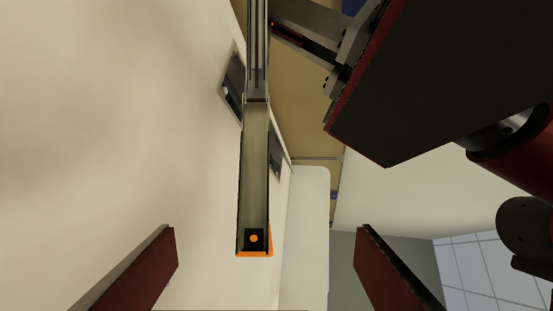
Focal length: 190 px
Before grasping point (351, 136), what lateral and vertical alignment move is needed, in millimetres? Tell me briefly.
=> 75 millimeters right and 44 millimeters up in the gripper's frame.
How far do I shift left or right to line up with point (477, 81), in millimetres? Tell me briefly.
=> 95 millimeters right or so.
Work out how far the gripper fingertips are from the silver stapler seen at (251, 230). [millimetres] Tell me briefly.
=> The gap is 11 millimeters.
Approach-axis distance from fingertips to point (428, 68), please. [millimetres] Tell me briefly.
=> About 15 millimeters.
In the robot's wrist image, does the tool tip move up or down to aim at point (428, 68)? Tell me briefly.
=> I'd say up.
